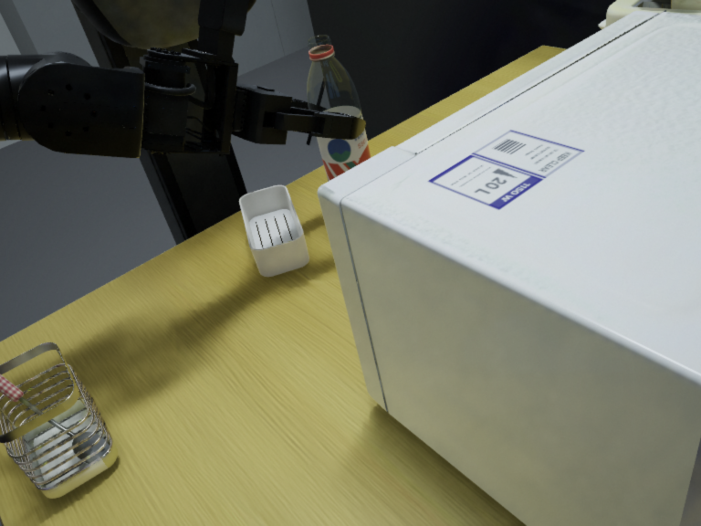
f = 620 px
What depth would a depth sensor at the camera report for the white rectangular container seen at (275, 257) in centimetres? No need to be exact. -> approx. 81 cm
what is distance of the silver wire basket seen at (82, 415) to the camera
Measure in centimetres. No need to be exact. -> approx. 67 cm
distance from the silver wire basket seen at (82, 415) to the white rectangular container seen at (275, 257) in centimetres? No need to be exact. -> approx. 29 cm
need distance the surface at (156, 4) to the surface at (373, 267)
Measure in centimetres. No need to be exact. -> approx. 50 cm
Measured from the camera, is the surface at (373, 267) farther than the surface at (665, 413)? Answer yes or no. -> yes
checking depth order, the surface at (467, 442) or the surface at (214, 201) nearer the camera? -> the surface at (467, 442)
